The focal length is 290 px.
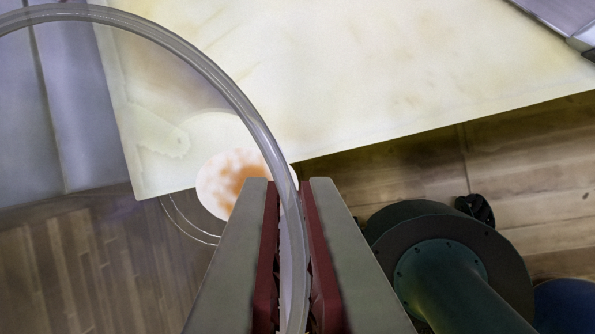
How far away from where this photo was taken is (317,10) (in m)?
0.286

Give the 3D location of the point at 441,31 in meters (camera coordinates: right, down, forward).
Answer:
(0.137, -0.129, 0.278)

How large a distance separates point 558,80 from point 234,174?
1.035 ft

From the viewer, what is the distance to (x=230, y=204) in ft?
0.410

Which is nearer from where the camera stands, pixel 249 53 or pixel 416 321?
pixel 249 53

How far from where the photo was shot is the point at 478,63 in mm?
278

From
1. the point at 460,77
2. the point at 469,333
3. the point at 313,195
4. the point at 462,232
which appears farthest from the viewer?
the point at 462,232

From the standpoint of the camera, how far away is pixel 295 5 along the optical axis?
28.8 centimetres

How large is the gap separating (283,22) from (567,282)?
47.57 inches

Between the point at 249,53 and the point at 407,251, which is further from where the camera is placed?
the point at 407,251

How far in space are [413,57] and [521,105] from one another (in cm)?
10.8

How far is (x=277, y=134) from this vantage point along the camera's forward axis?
30.1 cm

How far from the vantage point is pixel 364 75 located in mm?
288

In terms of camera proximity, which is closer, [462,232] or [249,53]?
[249,53]

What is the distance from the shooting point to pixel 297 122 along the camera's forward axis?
11.71 inches

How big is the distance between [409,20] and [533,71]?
0.121 meters

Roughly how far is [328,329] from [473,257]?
3.147 ft

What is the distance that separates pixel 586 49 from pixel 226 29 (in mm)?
331

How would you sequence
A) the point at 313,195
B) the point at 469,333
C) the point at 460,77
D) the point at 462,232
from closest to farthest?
the point at 313,195 < the point at 460,77 < the point at 469,333 < the point at 462,232

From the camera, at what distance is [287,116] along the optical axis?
29.8 cm

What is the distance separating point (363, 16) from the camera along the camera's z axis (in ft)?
0.928

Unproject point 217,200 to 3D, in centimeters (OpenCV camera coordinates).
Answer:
(-3.5, 1.5, 12.6)

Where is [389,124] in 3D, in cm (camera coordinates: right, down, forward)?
(9.0, -4.3, 29.0)
